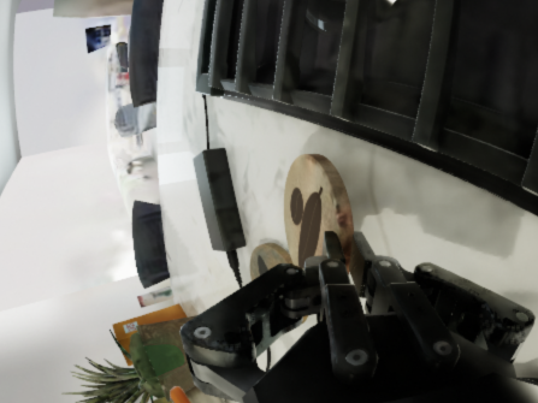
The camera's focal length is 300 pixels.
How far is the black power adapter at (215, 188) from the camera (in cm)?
36.1
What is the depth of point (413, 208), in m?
0.174
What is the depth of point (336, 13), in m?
0.195
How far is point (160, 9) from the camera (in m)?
0.573
